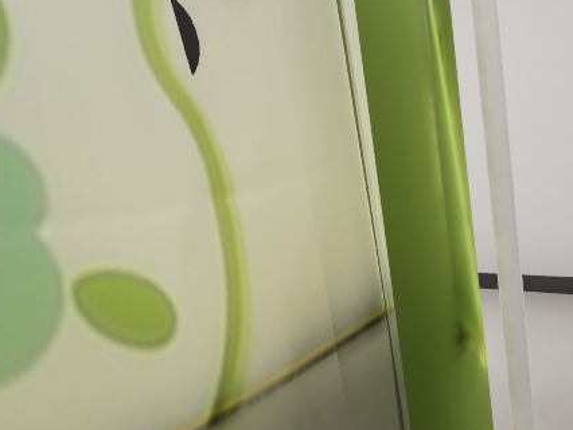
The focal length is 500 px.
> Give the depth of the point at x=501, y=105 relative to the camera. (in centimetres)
Roughly 46.9cm
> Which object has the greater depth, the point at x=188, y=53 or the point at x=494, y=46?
The point at x=494, y=46
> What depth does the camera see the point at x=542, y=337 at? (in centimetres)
Roughly 195.6cm
